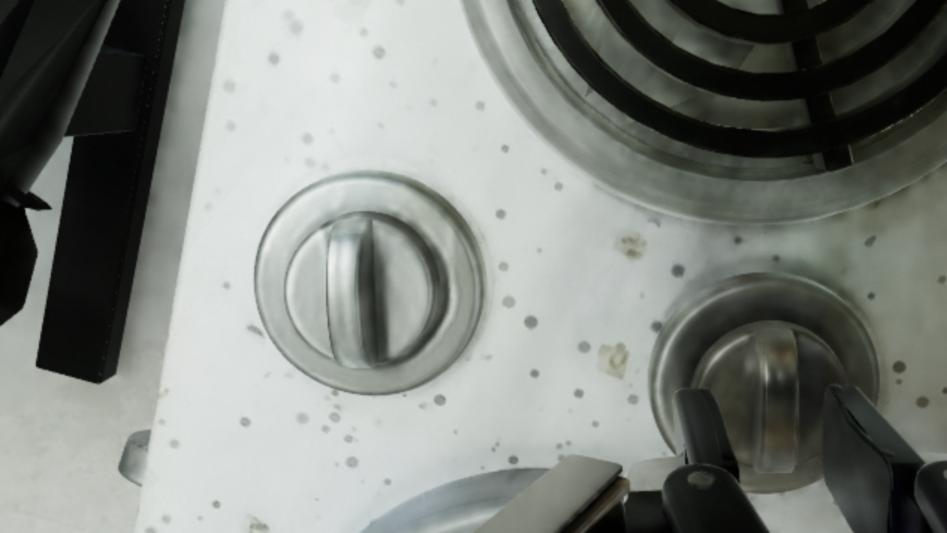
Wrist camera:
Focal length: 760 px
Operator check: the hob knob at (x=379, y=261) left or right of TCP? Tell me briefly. Left, as far as I can tell.
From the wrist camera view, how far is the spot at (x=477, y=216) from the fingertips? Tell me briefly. Something like 0.08 meters.
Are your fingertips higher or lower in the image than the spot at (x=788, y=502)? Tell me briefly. The fingertips are higher in the image.
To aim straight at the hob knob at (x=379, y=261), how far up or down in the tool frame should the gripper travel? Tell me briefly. About 0.03 meters up.
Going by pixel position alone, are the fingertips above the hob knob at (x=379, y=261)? No.
